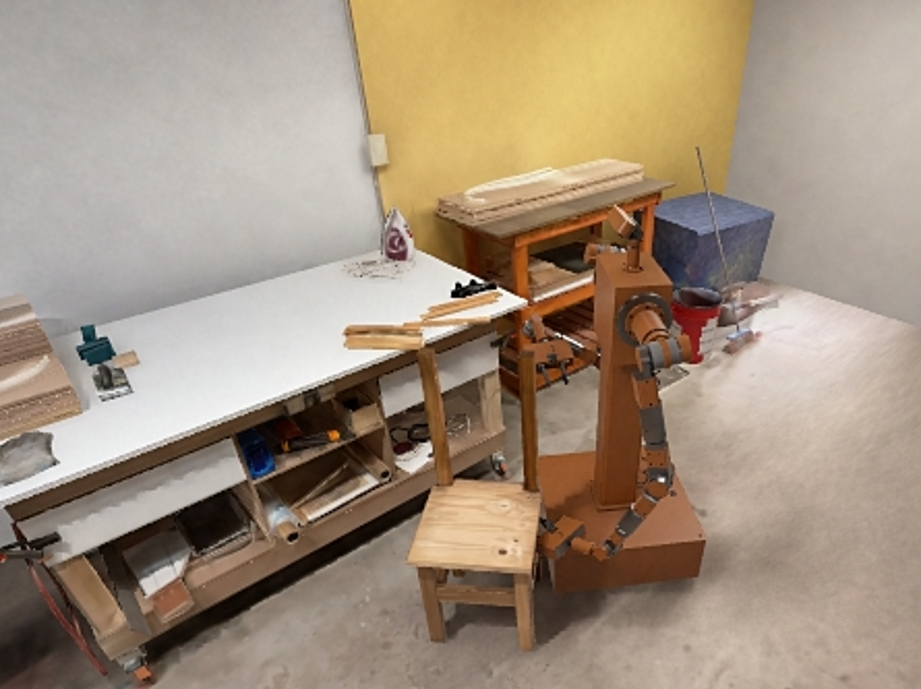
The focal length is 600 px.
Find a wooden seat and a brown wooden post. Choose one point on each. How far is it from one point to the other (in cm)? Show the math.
Wooden seat: pixel (456, 526), depth: about 192.3 cm
Brown wooden post: pixel (532, 466), depth: about 199.6 cm
Difference across the image: about 30.6 cm
Depth difference = 199.6 - 192.3 = 7.3 cm
Distance = sqrt(difference across the image^2 + depth difference^2) = sqrt(30.6^2 + 7.3^2) = 31.5 cm
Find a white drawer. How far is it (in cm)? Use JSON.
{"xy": [67, 536], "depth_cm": 166.3}
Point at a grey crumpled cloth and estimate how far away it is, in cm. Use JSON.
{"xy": [21, 456], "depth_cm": 156.5}
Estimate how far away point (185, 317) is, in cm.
227.1
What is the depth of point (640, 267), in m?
1.805
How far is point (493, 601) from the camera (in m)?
1.963
